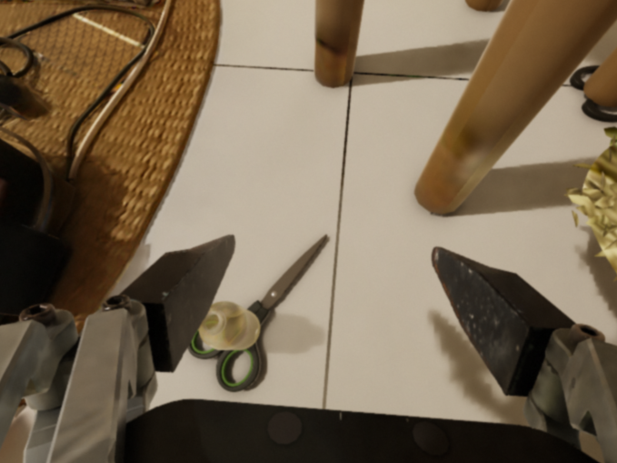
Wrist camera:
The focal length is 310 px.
range to the small yellow bottle at [222, 328] (millimeters) = 214
line length the small yellow bottle at [222, 328] to the point at [134, 286] (millimeters) = 148
depth at the point at [294, 266] (millimeters) = 323
depth of the point at [94, 102] (millimeters) = 404
